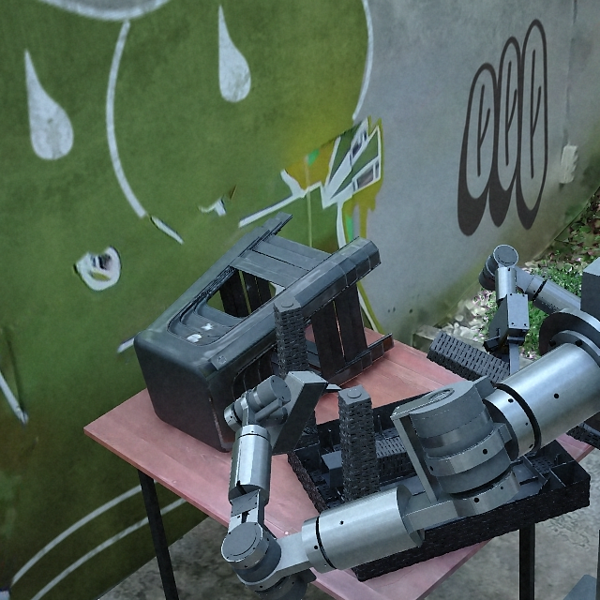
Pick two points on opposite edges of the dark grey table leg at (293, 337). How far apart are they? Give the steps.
Actual size ≈ 6.8 cm
Edge pixels: (276, 340), (305, 336)
Size in the image = √((305 − 276)² + (340 − 336)²) = 29 px
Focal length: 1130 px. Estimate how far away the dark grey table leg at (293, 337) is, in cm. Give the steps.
Distance from the camera = focal length × actual size ÷ size in the image = 1130 × 6.8 ÷ 29 = 265.0 cm
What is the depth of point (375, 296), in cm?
403.2
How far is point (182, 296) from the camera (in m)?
2.842
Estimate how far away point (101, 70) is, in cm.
280.8
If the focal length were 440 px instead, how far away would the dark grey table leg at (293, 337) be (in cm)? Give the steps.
Distance from the camera = focal length × actual size ÷ size in the image = 440 × 6.8 ÷ 29 = 103.2 cm
